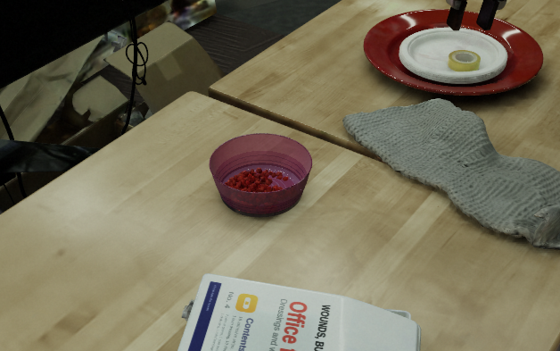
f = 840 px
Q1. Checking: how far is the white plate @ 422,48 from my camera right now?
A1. Approximately 125.0cm.

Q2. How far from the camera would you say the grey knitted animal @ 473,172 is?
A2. Approximately 100.4cm.

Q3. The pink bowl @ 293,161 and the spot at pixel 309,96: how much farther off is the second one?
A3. Approximately 15.9cm.

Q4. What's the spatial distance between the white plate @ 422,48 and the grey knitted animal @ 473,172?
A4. Approximately 30.9cm.

